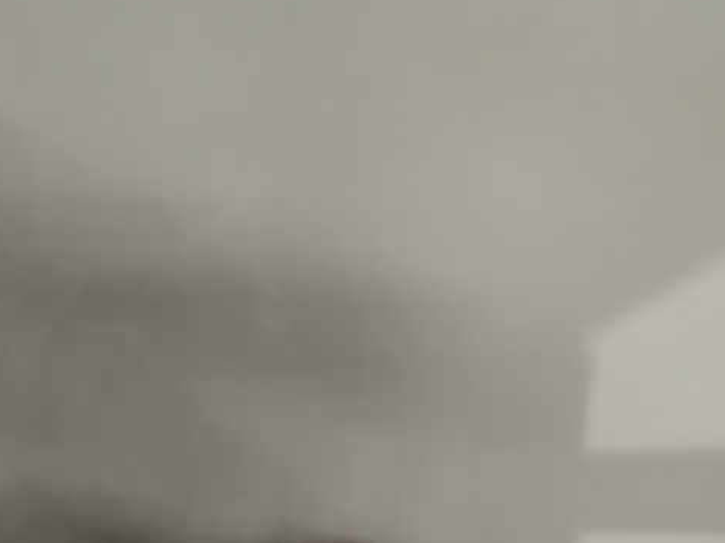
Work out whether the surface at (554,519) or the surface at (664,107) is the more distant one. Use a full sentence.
Out of the surface at (554,519) and the surface at (664,107), the one further from the camera is the surface at (554,519).
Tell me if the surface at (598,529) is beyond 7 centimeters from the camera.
yes
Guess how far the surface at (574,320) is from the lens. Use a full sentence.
Relative to the camera, the surface at (574,320) sits at a depth of 8.5 centimeters.
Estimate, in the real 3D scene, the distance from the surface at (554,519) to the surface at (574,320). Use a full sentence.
From the surface at (554,519) to the surface at (574,320) it is 3.4 centimeters.
